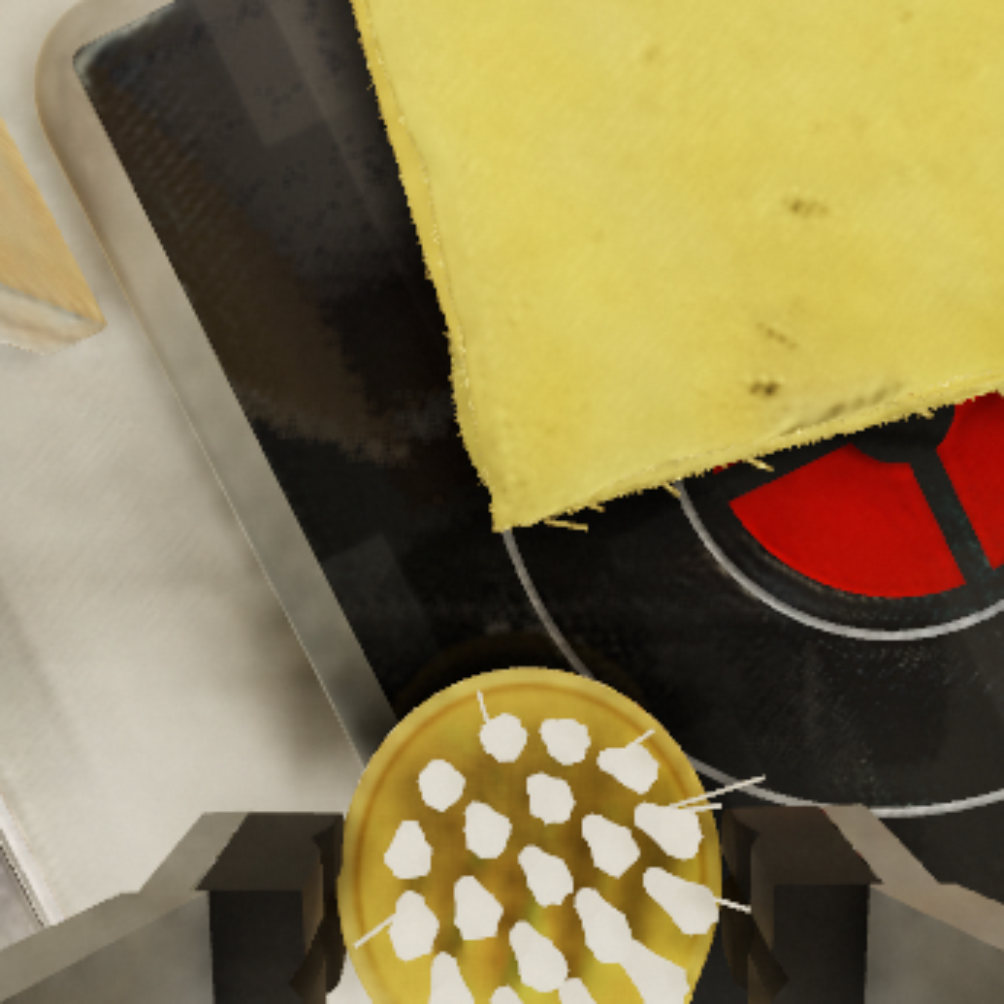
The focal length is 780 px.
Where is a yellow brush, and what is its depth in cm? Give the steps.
Pixel: (510, 976)
Edges: (357, 788), (695, 987)
Apparent size = sqrt((695 - 357)^2 + (987 - 788)^2) = 392 px
Actual size: about 3.9 cm
Distance = focal length * actual size / apparent size = 780 * 3.9 / 392 = 7.8 cm
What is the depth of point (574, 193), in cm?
9.4
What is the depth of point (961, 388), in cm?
9.8
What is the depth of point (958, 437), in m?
0.102
